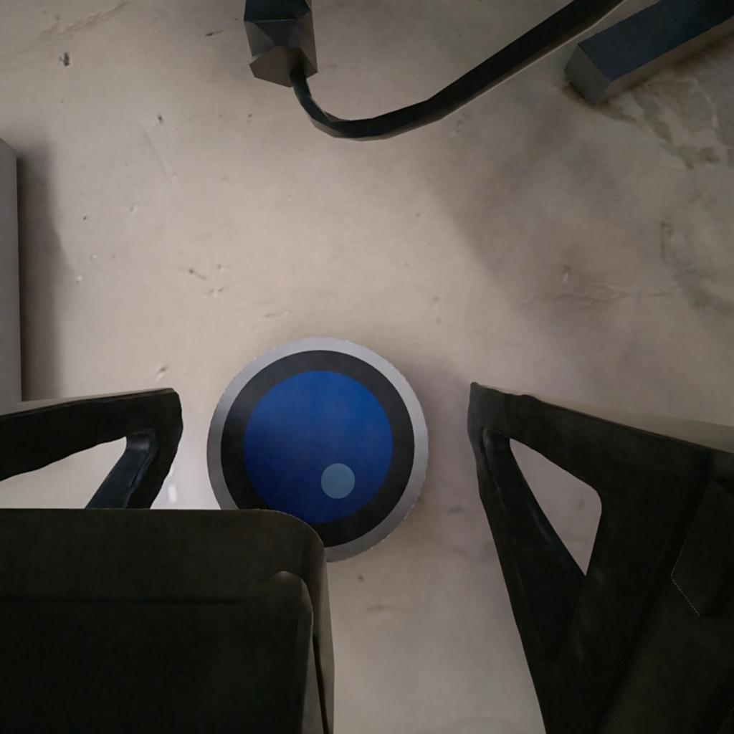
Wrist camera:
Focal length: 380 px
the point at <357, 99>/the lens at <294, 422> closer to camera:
the lens at <294, 422>
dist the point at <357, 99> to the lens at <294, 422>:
5.9 inches
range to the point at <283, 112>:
6.5 inches
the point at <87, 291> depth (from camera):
5.9 inches
